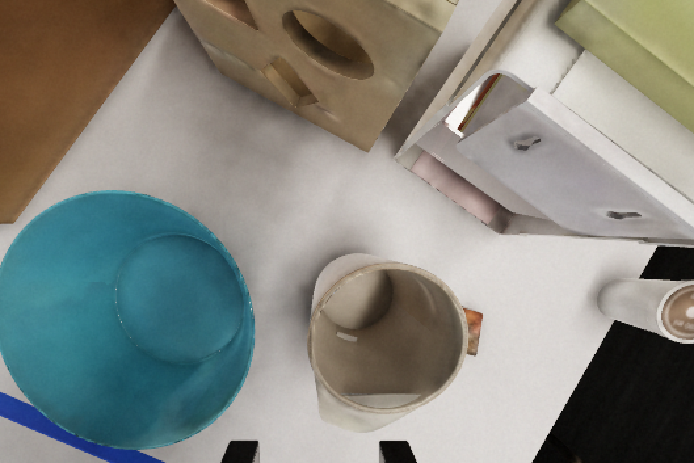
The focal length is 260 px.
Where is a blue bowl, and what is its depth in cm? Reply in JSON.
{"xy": [165, 342], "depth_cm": 24.4}
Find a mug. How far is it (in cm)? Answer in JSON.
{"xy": [404, 348], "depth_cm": 18.3}
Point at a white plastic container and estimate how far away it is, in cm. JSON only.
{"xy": [631, 180], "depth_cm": 9.2}
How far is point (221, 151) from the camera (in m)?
0.229
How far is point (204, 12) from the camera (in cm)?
14.7
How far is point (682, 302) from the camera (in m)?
0.189
